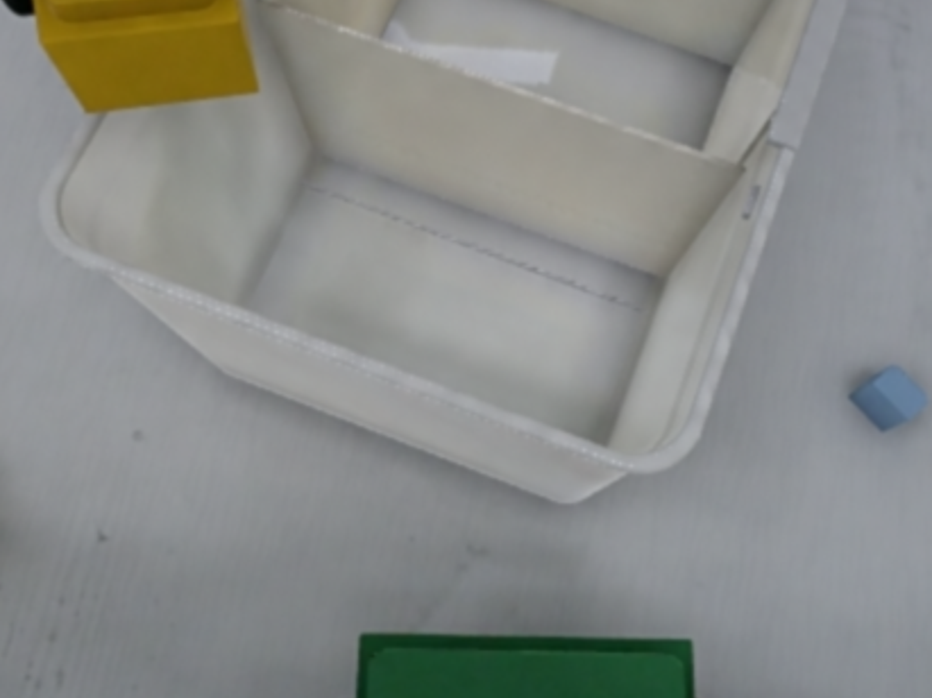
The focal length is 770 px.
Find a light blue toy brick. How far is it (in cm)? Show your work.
Location: (894, 404)
Opposite edges: (869, 378), (910, 419)
Apparent span = sqrt((910 - 869)**2 + (419 - 378)**2) = 58 px
Physical span ~ 1.7 cm
Depth = focal length * physical span / apparent span = 770 * 1.7 / 58 = 22.6 cm
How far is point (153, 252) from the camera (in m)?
0.20
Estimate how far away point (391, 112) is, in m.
0.22
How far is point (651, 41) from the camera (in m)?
0.28
